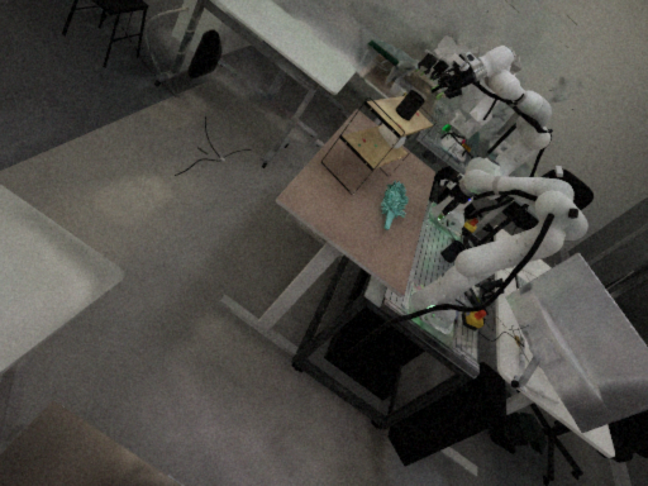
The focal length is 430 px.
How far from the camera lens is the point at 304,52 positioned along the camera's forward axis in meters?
2.684

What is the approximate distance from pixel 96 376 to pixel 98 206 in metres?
0.893

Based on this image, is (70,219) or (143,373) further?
(70,219)

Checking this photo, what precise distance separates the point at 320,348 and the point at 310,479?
60.2 cm

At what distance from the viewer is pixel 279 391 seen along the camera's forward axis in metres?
2.085

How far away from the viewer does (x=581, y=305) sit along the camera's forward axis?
1.689 metres

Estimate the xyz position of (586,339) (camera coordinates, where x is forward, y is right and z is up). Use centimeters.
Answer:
(165.7, 100.7, -37.1)

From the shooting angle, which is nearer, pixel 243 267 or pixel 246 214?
pixel 243 267

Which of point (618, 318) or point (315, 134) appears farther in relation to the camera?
point (315, 134)

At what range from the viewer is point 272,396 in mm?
2050

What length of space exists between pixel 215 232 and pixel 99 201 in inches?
24.37

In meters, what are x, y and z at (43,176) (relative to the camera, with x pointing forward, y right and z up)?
(2.116, -1.373, 0.325)

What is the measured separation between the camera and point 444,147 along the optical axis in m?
3.293

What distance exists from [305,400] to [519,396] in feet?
3.341

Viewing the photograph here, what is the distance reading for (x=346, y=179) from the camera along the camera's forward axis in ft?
6.382

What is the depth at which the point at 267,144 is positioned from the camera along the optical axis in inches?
133.56

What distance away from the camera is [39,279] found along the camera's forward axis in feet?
3.130
